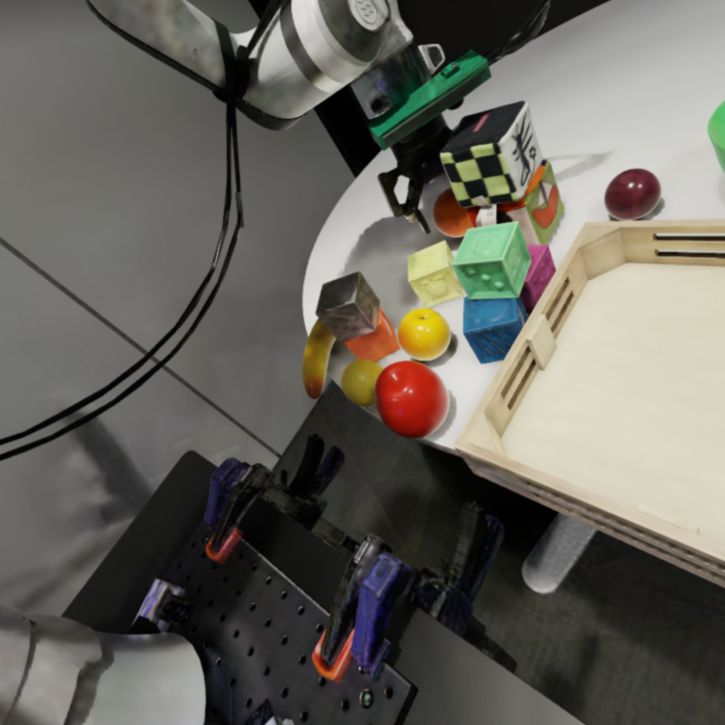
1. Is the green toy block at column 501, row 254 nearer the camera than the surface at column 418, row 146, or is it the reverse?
the green toy block at column 501, row 254
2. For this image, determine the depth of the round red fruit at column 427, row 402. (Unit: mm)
439 millimeters
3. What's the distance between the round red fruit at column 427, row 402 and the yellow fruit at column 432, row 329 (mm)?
96 millimeters
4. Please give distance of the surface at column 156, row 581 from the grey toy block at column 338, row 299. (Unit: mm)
362 millimeters
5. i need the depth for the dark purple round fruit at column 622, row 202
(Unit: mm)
494 millimeters
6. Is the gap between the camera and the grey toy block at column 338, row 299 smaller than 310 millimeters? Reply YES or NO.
NO
